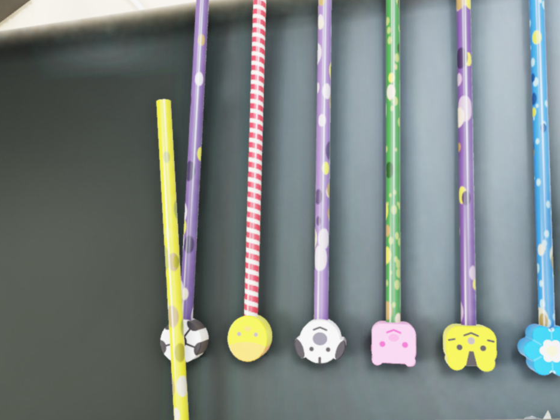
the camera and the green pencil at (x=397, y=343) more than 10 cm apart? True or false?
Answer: true
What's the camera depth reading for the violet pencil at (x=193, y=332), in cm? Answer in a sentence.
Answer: Looking through the camera, the violet pencil at (x=193, y=332) is about 28.8 cm away.
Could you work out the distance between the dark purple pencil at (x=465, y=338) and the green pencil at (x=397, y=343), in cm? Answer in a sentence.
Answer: The dark purple pencil at (x=465, y=338) and the green pencil at (x=397, y=343) sit about 3.1 cm from each other.
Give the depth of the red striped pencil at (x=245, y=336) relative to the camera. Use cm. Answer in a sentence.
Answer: The red striped pencil at (x=245, y=336) appears at a camera distance of 28.4 cm.
